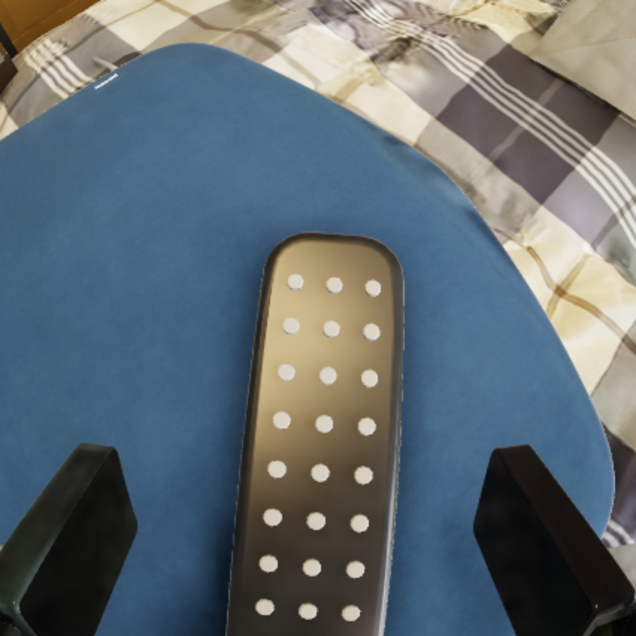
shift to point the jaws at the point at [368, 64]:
6.0 cm to the right; 17.8 cm up
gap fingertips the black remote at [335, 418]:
4.3 cm
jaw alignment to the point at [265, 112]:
2.0 cm to the left; 8.4 cm up
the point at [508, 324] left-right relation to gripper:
Right
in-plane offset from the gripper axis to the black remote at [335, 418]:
0.8 cm to the right; 1.2 cm down
